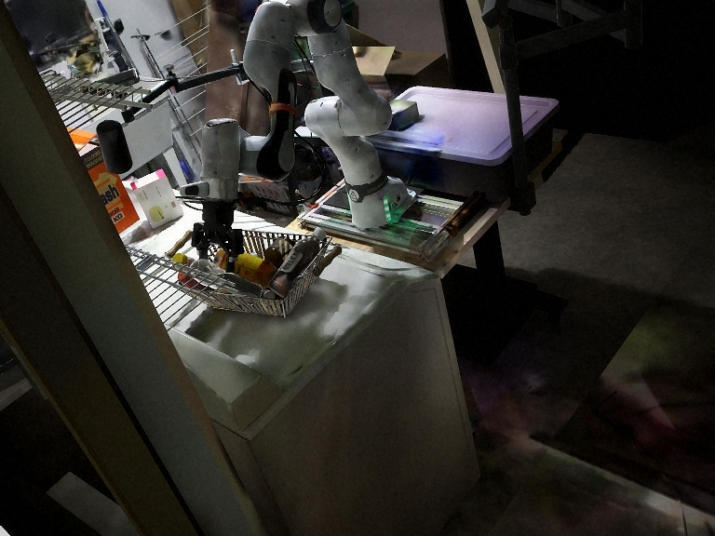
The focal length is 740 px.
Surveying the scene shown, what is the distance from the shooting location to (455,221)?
211.5 cm

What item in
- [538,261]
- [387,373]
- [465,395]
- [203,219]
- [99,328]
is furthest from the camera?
[538,261]

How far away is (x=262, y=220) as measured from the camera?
2.31 m

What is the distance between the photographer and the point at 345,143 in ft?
6.75

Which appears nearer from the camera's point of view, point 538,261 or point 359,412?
point 359,412

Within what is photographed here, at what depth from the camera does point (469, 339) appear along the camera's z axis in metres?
2.57

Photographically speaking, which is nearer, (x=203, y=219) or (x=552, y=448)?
(x=203, y=219)

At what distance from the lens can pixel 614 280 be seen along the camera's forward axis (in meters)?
2.98

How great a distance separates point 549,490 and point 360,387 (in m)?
0.88

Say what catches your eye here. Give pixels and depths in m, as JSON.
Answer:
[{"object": "slatted basket", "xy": [289, 304], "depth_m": 1.725}, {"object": "black cylinder", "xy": [119, 151], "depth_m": 1.125}]

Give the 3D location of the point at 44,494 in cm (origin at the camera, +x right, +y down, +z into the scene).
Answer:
(-110.2, 79.7, 258.6)

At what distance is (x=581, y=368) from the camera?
2.64m

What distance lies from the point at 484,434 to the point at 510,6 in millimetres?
1390

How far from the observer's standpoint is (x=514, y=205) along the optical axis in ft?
7.28

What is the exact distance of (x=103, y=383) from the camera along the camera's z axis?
791 millimetres

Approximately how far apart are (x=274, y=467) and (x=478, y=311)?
1291 mm

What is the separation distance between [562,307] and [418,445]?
1.01m

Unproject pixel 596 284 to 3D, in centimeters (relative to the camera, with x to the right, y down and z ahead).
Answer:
(97.1, 6.6, 299.0)
